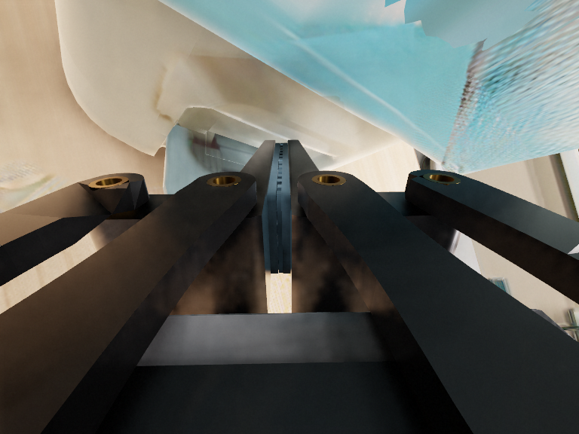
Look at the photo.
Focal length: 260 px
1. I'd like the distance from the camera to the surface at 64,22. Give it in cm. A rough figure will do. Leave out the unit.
9
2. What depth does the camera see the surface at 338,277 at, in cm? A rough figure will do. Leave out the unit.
5
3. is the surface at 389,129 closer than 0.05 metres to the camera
No.
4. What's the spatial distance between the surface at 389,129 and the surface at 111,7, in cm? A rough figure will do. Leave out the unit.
8
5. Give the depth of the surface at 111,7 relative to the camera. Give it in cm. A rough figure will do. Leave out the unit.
7
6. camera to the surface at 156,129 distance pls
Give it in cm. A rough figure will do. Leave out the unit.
11
